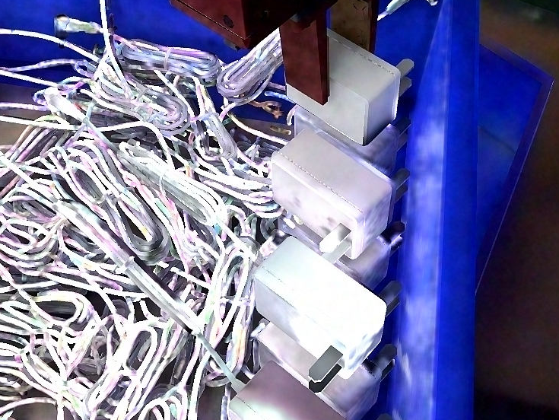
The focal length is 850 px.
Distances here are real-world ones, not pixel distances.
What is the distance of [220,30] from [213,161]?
0.143 m

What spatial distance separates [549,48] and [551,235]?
0.333 metres

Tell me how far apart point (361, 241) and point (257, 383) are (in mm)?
91

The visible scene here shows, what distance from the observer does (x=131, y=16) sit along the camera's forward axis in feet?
1.579

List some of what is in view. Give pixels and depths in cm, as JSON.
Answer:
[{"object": "white power adapter", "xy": [306, 317], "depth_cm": 34.4}]

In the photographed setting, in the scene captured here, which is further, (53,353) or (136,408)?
(53,353)

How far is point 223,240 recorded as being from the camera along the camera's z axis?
0.415 meters

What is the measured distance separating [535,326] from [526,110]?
25.9cm

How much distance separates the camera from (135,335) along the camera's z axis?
0.355m

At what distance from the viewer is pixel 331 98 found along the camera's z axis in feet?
1.316

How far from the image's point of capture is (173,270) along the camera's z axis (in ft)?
1.377

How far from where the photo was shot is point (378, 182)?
0.377 m

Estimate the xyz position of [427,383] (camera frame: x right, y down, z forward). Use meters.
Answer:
(0.054, 0.063, 0.315)

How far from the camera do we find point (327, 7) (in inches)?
13.28

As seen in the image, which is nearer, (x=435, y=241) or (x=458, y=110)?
(x=435, y=241)

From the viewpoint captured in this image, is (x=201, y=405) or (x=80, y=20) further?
(x=80, y=20)

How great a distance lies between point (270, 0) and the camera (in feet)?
0.982

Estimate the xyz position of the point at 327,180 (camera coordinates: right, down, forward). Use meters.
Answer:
(0.021, -0.013, 0.378)
